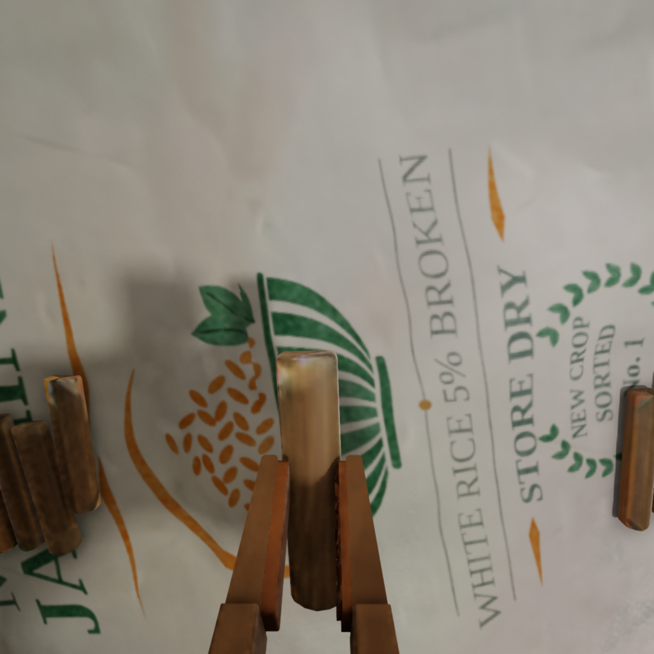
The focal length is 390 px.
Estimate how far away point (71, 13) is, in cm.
15.5
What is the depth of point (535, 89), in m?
0.160
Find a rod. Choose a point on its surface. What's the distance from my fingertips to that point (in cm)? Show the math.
Where the fingertips would meet: at (312, 472), depth: about 10.9 cm
Rod: at (57, 527), depth: about 21.1 cm
Forward = object depth - fingertip depth = 21.1 - 10.9 = 10.2 cm
Right of the fingertips: about -14.1 cm
Down from the fingertips: about 6.7 cm
Distance = sqrt(forward^2 + right^2 + down^2) = sqrt(10.2^2 + (-14.1)^2 + 6.7^2) = 18.6 cm
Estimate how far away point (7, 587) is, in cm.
23.2
